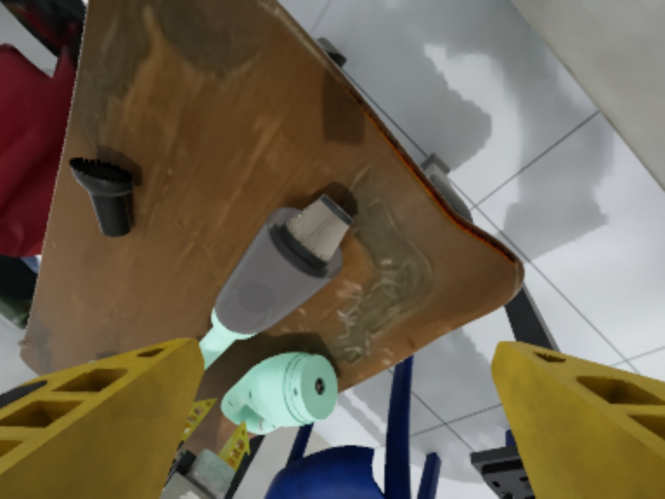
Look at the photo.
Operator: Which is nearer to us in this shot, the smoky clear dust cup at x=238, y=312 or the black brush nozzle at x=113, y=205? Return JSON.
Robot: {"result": "smoky clear dust cup"}
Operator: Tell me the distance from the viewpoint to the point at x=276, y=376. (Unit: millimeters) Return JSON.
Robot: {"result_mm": 322}
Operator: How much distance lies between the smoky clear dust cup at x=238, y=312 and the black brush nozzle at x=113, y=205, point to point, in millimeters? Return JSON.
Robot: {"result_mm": 212}
